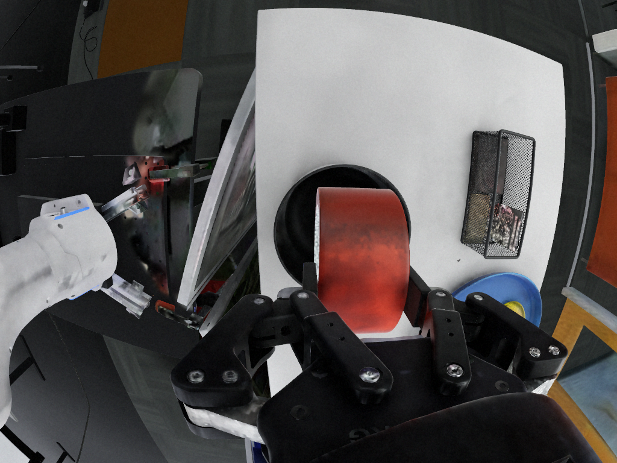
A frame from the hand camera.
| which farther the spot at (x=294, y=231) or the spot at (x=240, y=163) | the spot at (x=240, y=163) |
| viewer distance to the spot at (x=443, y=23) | 262 millimeters |
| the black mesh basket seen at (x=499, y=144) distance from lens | 247 millimeters |
